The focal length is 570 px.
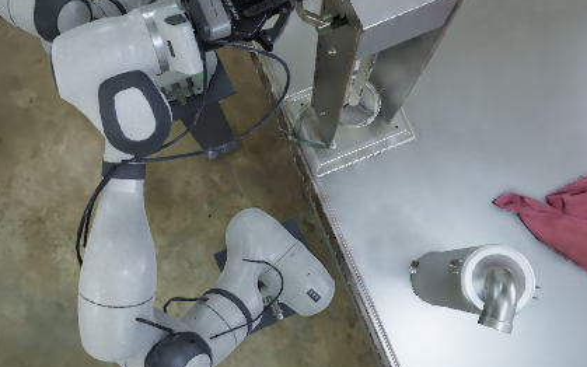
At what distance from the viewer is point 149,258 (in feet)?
2.649

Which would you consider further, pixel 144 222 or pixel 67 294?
pixel 67 294

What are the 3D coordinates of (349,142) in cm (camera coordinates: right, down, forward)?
(14.8, -11.0, 153.2)

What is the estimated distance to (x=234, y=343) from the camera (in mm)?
1025

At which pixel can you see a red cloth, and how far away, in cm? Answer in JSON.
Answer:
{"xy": [569, 227], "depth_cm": 151.0}

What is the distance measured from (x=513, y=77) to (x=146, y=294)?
1.204 m

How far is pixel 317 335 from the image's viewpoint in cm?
225.2

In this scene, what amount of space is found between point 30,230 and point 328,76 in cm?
168.7

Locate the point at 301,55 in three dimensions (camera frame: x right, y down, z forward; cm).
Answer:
(2.2, -35.8, 159.9)

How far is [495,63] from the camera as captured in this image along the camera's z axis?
1591mm

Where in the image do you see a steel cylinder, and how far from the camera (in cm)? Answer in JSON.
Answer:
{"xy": [486, 294], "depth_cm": 100.8}

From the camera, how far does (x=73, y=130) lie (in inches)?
94.13

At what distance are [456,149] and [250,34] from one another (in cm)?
94.3

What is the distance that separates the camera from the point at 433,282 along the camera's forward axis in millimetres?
1256

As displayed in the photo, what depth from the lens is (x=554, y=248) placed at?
1.505m

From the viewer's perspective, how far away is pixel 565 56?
159.3 cm

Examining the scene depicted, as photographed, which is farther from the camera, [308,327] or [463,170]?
[308,327]

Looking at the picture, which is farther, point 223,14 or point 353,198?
point 353,198

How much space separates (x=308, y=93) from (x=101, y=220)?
85.6cm
